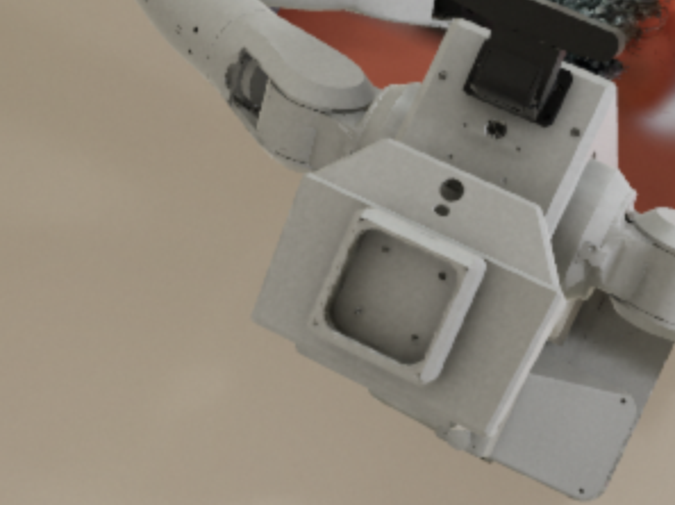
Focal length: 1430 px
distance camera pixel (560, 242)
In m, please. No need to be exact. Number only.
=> 1.5
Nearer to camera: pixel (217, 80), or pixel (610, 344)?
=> pixel (217, 80)
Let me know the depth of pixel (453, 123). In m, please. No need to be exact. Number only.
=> 1.5
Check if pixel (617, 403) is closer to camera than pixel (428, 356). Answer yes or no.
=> No
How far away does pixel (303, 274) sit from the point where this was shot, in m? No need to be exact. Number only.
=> 1.4
